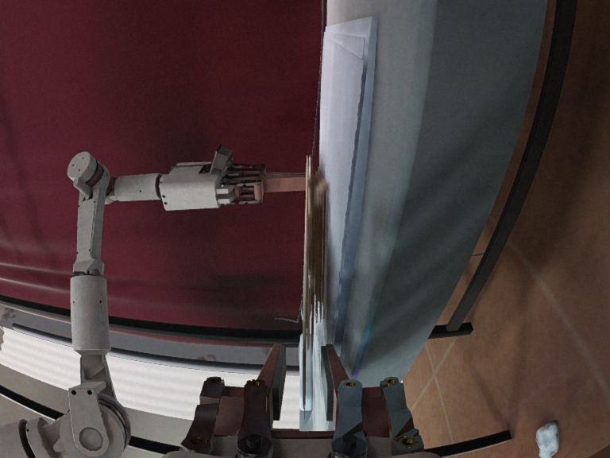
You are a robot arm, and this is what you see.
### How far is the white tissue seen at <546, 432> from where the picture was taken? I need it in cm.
About 36.3 cm

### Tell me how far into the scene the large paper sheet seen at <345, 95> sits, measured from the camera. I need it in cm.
About 15.0 cm

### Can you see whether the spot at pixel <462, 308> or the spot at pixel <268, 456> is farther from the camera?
The spot at pixel <462, 308>

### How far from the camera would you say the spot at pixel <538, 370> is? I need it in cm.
About 45.5 cm

